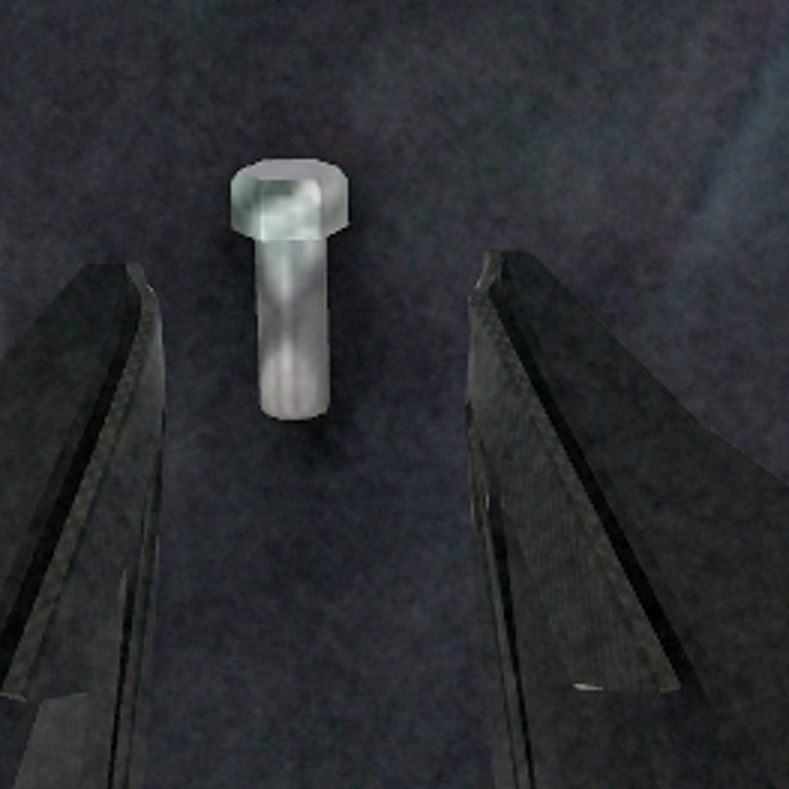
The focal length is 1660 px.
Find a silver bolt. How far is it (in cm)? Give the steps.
Location: (283, 187)
Edges: (289, 159), (289, 420)
Apparent size = 420 - 159 = 261 px
Actual size ≈ 2.2 cm
Distance = focal length · actual size / apparent size = 1660 · 2.2 / 261 = 14.0 cm
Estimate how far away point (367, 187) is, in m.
0.14
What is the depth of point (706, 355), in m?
0.15
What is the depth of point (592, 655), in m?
0.08
